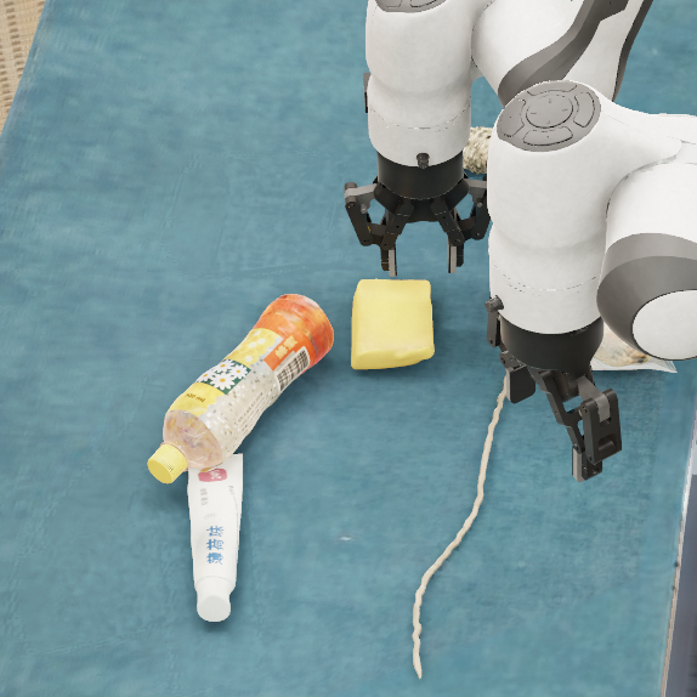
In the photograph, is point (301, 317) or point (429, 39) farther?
point (301, 317)

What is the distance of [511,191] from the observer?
199.9 centimetres

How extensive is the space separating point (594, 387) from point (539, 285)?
0.117m

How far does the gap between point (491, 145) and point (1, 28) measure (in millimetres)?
1791

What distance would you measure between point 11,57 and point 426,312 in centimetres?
119.9

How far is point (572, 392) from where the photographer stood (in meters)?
2.142

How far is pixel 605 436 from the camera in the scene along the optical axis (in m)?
2.143

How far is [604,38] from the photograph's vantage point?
239.7 centimetres

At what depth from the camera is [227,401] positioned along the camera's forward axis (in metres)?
2.597

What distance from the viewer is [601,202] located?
2013 millimetres

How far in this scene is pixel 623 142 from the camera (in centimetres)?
198.6

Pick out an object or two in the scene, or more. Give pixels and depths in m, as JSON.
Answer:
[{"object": "beige cord", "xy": [418, 594], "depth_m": 2.515}, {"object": "plastic drink bottle", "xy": [204, 436], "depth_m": 2.581}, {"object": "yellow block", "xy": [396, 329], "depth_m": 2.687}, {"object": "white toothpaste tube", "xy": [207, 493], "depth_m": 2.589}]

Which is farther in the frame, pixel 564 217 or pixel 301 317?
pixel 301 317

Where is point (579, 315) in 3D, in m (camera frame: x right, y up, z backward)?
(0.162, 0.023, -2.080)

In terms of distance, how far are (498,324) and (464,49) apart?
334 millimetres

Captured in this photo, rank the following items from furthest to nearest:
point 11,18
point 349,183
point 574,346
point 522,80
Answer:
point 11,18, point 349,183, point 522,80, point 574,346

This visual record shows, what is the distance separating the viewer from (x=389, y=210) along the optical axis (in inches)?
102.86

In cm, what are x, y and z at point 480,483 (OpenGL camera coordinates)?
(11.5, -11.8, -259.2)
